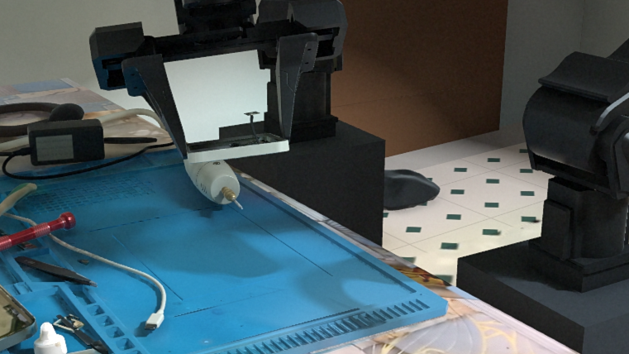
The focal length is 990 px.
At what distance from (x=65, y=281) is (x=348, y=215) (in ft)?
1.425

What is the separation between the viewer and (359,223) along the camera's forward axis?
113.3 centimetres

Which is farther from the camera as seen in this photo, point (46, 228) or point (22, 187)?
point (22, 187)

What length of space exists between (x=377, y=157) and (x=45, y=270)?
1.531 ft

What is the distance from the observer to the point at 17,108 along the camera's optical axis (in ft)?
3.949

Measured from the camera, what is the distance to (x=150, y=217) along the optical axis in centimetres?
87.7

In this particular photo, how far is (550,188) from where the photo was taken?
0.756m

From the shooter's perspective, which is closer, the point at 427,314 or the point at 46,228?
the point at 427,314

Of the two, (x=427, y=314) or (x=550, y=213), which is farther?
(x=550, y=213)

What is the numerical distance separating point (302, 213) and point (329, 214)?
0.749 feet

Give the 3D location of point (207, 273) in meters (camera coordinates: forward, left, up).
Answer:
(0.767, 0.083, -0.074)

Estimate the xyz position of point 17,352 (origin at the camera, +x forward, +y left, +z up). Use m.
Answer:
(0.649, 0.194, -0.115)

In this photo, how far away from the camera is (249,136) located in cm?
83.5

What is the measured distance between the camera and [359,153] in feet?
3.623

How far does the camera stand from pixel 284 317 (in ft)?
2.291

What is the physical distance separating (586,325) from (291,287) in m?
0.215

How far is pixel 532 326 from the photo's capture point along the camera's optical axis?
0.742 metres
